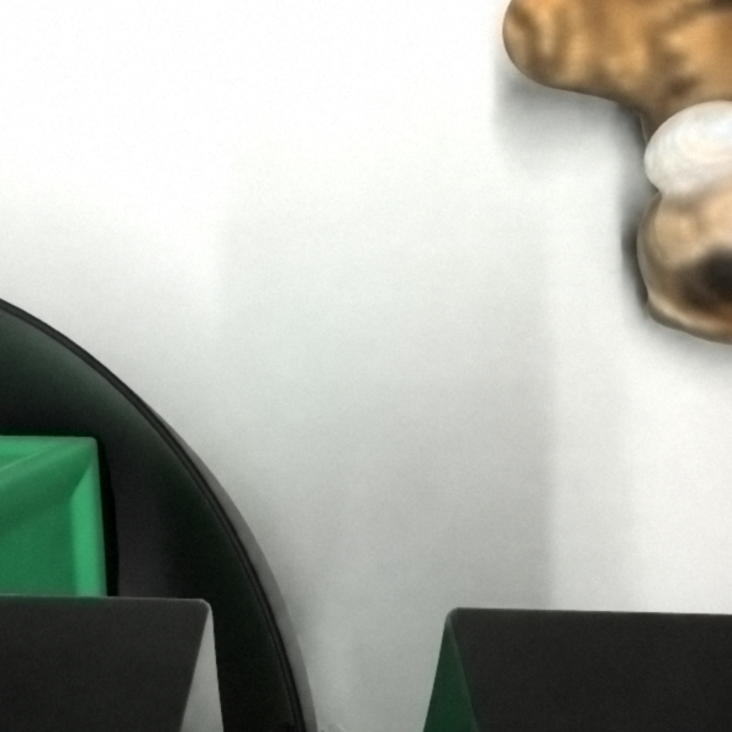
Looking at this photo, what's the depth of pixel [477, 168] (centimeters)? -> Roughly 26 centimeters from the viewpoint.
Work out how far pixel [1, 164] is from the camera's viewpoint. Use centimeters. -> Depth: 28 centimeters.
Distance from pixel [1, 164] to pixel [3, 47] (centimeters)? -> 4 centimeters or so.
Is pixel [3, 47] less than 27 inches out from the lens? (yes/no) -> Yes.
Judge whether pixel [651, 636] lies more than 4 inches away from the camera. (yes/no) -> No.
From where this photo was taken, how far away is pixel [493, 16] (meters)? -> Roughly 0.26 meters.
